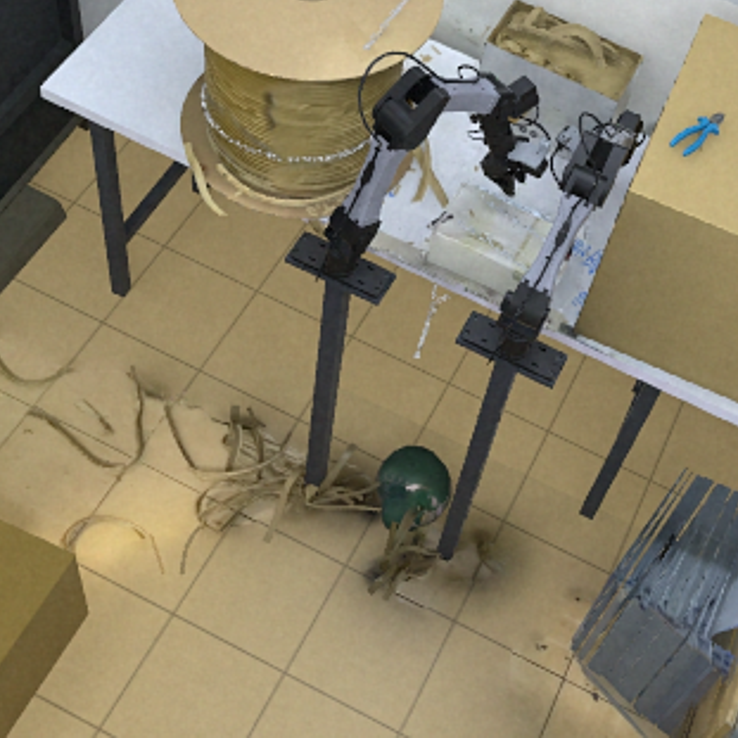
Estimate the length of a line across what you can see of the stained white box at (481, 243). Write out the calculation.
True size ≈ 18.2 cm
Edge pixels: (465, 277), (502, 199)
Size in the image = √((502 - 465)² + (277 - 199)²) = 86 px
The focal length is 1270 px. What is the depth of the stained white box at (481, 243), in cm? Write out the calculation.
Depth = focal length × true size / size in the image = 1270 × 18.2 / 86 = 268.8 cm
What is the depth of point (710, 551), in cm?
288.7
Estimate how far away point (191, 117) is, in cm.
281.5
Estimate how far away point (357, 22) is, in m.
2.467
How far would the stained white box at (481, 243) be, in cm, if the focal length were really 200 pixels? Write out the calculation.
Depth = focal length × true size / size in the image = 200 × 18.2 / 86 = 42.3 cm
